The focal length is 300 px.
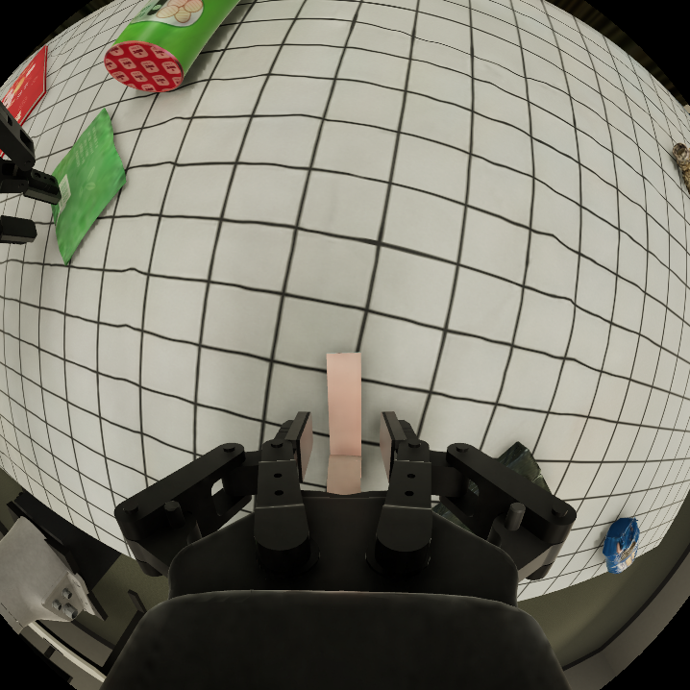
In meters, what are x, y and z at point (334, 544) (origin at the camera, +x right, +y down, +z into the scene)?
(-0.002, 0.048, 0.059)

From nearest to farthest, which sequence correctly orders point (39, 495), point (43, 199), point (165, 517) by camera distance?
point (165, 517)
point (43, 199)
point (39, 495)

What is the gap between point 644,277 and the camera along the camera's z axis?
5.95 inches

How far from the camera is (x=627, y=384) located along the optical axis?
0.537 feet

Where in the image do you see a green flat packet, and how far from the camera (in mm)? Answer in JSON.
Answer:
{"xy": [90, 175], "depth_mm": 139}

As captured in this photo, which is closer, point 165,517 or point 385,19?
point 165,517

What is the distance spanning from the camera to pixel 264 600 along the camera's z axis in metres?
0.022

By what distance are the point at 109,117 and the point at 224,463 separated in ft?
0.902

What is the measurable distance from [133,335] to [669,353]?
0.453 meters

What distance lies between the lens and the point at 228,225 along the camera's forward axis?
0.152 m

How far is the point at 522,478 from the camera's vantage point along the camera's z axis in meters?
0.078

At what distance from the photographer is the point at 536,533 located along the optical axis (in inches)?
2.30

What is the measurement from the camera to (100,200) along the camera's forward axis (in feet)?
0.472

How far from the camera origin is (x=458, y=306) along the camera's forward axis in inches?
6.21

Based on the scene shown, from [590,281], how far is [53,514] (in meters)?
0.695

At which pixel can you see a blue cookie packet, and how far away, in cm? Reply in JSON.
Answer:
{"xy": [615, 535], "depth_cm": 16.8}

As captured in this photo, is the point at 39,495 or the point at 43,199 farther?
the point at 39,495

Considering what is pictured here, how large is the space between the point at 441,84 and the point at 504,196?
91mm

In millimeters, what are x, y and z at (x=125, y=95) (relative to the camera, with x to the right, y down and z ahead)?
(-182, -212, 134)
